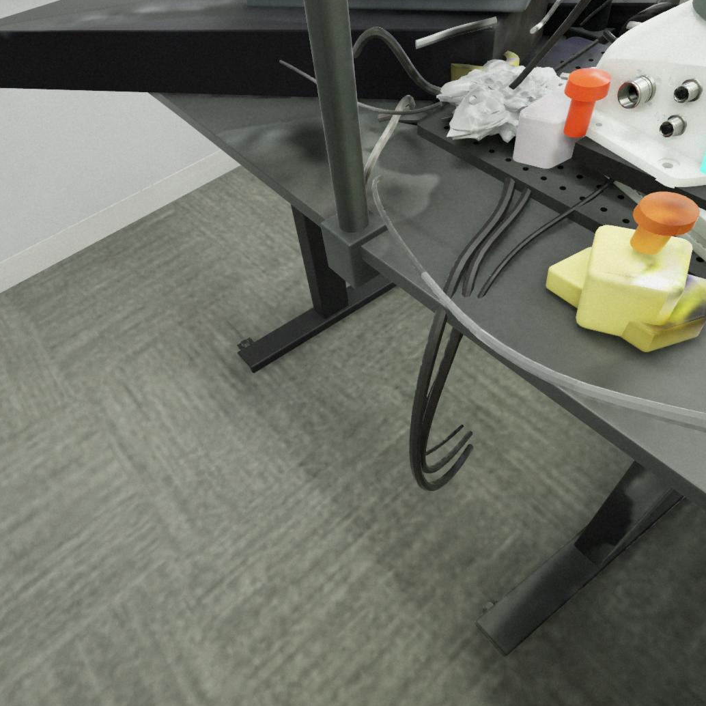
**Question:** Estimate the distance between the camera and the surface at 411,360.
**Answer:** From the lens, the surface at 411,360 is about 1.476 metres away.

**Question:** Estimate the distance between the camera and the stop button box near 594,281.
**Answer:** From the lens, the stop button box near 594,281 is about 0.386 metres away.

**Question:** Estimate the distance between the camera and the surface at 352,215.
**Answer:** From the lens, the surface at 352,215 is about 0.498 metres away.

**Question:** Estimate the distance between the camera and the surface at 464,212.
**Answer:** From the lens, the surface at 464,212 is about 0.531 metres away.

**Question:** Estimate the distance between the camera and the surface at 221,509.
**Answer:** From the lens, the surface at 221,509 is about 1.275 metres away.

